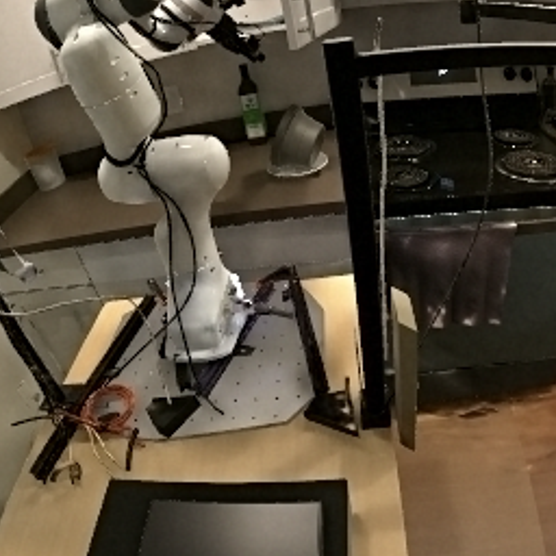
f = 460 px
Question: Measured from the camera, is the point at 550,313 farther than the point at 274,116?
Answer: no

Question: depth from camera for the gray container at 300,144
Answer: 1.35 meters

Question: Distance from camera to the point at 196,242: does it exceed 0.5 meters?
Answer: yes

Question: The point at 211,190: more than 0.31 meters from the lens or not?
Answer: yes

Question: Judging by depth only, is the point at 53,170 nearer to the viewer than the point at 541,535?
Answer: no

